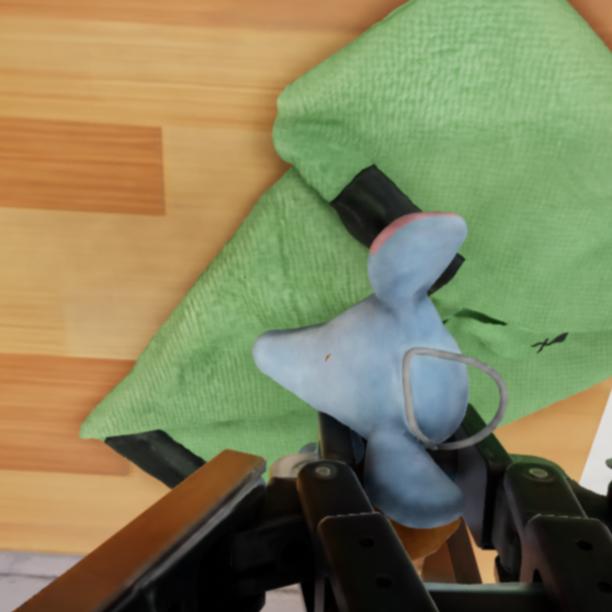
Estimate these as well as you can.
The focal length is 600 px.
(1) Which is the closer of the two, pixel 184,428 or pixel 81,77? Use a full sentence.
Solution: Of pixel 184,428 and pixel 81,77, the one in front from the camera's view is pixel 81,77.
(2) What's the camera's distance to pixel 567,477? Use a full sentence.
Solution: The depth of pixel 567,477 is 13.2 centimeters.
(3) How far off is pixel 203,216 from whoever took this picture? Use a full sentence.
Solution: The z-distance from the camera to pixel 203,216 is 20.8 centimeters.
(4) What's the distance to pixel 522,417 from the camera position? Use a full sentence.
Solution: From the viewpoint of this photo, pixel 522,417 is 24.5 centimeters away.
(5) Assess if pixel 121,89 is at a larger distance from the camera than pixel 74,381.
Solution: No
